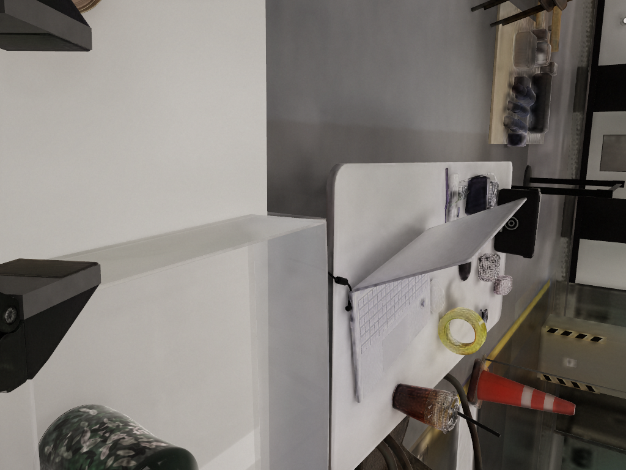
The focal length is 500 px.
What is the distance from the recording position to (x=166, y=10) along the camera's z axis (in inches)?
14.89

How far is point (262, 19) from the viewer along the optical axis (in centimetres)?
46.9

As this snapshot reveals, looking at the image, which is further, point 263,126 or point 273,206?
point 273,206

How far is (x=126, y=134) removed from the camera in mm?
361

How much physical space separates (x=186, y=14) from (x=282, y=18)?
1.421m

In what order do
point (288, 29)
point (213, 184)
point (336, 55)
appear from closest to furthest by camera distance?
point (213, 184), point (288, 29), point (336, 55)

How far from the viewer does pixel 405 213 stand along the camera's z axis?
3.468 ft

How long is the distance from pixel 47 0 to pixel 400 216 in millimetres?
948

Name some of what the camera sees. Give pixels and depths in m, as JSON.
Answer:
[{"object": "iced coffee", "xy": [421, 409], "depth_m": 1.054}, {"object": "laptop", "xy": [392, 306], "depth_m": 1.020}]

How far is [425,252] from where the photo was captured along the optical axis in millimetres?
905

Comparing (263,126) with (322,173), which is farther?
(322,173)

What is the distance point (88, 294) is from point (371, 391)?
935mm

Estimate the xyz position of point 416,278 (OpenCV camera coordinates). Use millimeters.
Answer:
(231, 96, 1111)

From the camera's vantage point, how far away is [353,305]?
0.878 metres

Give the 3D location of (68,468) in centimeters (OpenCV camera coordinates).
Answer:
(-14.4, 13.7, 29.3)

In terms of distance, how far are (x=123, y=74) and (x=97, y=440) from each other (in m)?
0.243

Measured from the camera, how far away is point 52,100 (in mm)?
314

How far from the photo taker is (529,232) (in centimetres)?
162.5
